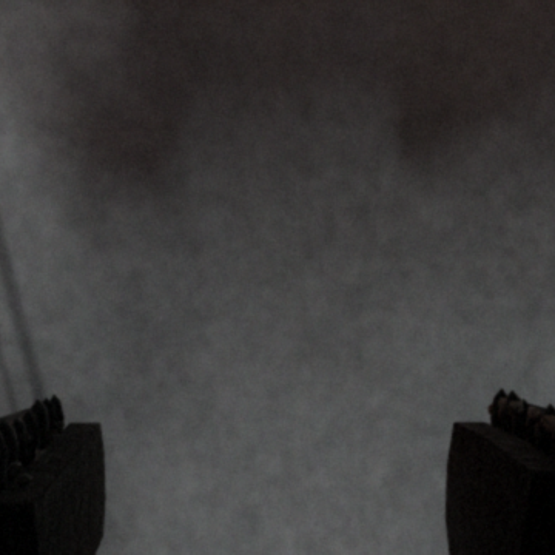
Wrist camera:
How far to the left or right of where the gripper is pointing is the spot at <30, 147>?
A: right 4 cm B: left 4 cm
B

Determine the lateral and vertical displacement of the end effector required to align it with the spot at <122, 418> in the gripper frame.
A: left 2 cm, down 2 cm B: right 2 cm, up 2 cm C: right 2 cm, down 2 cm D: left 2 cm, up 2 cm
A

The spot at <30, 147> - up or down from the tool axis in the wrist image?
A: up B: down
A

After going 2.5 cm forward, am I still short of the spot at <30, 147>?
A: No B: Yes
B

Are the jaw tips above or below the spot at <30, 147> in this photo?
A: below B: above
A

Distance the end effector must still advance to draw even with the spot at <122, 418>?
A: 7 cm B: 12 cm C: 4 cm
C

